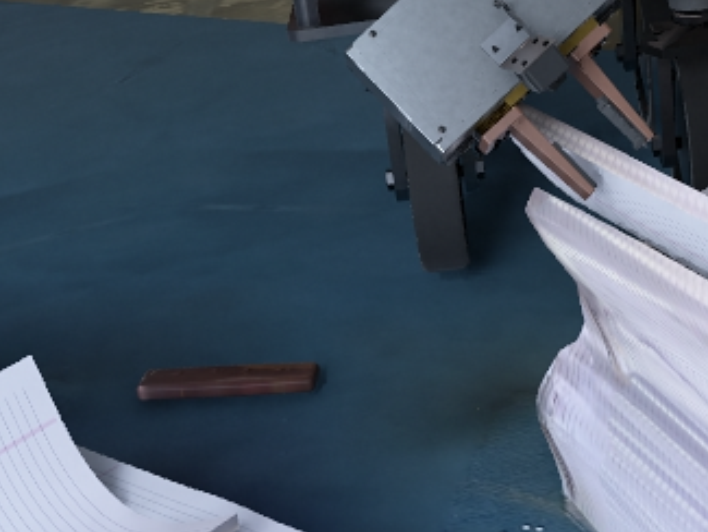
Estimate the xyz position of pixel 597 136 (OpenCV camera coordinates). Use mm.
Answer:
(282, -150, 1867)

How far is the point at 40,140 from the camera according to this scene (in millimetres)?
2179

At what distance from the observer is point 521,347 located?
1.410 metres

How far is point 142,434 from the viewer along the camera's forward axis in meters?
1.365

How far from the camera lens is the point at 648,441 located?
104.1cm

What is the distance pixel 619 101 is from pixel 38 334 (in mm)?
828

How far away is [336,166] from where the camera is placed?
190.6 cm

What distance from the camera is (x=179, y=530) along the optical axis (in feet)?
3.338

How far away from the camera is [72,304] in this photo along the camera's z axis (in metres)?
1.648

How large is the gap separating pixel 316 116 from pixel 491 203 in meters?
0.433

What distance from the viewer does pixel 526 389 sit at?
1.340 meters

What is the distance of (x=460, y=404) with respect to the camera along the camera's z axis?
1333 millimetres

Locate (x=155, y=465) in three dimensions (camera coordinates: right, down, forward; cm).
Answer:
(-16.5, 16.6, 131.3)

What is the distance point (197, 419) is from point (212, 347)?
13.9cm

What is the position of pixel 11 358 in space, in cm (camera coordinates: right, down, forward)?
(-33.5, 9.1, 154.7)
